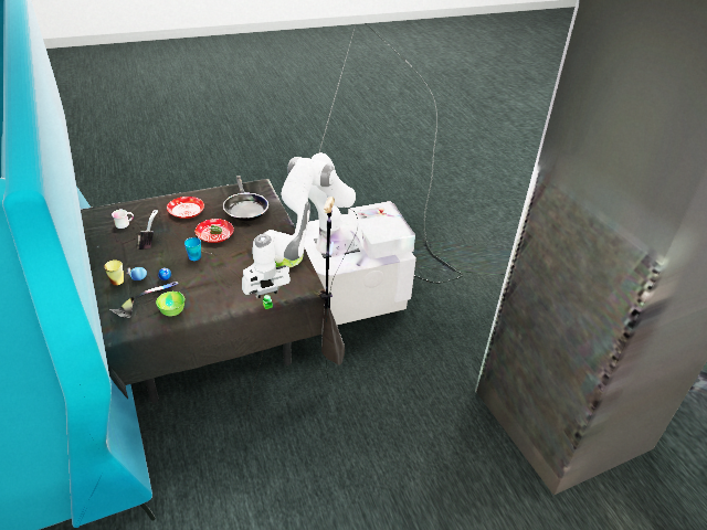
Depth to the green bowl @ (168, 304), please. A rough figure will do.
=> Roughly 2.6 m.
Find the distance between the spot at pixel (194, 239) and the camera. A rough figure will do.
=> Roughly 2.8 m.
I wonder if the spot at pixel (229, 205) is further away from the camera than the spot at pixel (130, 310).
=> Yes.
